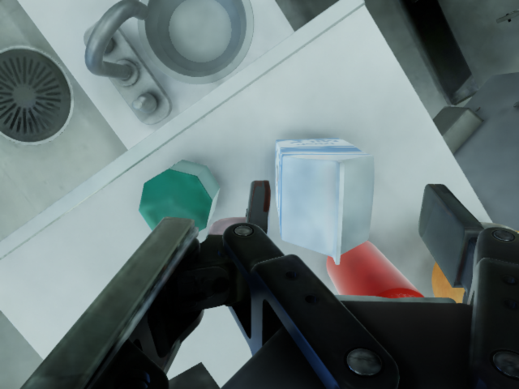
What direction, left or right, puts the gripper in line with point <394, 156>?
Right.
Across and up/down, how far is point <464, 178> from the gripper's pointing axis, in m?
Right: 0.090m; down: 0.025m.
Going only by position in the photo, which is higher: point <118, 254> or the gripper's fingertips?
The gripper's fingertips.
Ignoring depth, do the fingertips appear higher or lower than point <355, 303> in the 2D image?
Higher.
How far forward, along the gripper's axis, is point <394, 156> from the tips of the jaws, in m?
0.089m.
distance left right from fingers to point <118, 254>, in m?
Left: 0.126m.
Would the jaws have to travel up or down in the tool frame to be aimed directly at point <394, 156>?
Down.
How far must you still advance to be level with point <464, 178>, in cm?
8.6cm.
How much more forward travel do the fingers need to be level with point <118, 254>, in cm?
7.2cm.
